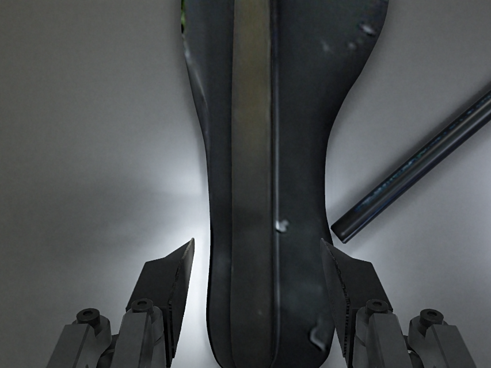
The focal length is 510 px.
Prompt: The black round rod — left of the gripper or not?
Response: no

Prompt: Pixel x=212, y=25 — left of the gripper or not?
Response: yes

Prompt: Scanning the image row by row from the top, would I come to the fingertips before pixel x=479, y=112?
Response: no

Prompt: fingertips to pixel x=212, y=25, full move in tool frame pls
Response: 1.9 cm left, 7.9 cm up, 4.9 cm forward

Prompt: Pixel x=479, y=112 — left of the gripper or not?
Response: no

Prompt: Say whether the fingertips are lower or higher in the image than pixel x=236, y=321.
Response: higher

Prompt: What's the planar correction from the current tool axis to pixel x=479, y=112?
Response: 9.4 cm right, 4.4 cm up

